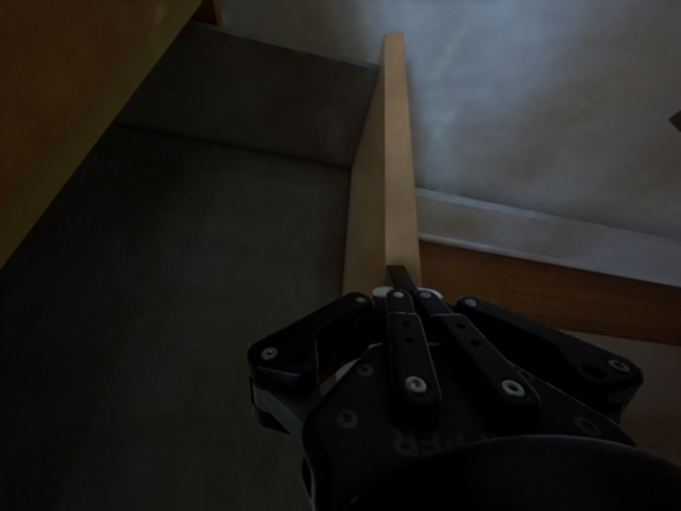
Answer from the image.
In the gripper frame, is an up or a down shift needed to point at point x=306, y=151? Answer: up
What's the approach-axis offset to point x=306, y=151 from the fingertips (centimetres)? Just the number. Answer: 33.1
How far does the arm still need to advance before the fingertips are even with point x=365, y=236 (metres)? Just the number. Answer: 0.101
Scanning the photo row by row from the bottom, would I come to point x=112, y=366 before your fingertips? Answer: yes
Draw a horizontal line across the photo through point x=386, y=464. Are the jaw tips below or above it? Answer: above
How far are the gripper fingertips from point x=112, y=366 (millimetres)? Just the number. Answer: 315
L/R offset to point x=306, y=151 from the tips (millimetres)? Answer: 97 left
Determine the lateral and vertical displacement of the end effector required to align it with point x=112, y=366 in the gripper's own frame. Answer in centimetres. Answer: 27.6 left, 13.6 down
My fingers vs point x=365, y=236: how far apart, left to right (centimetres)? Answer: 1.0 left
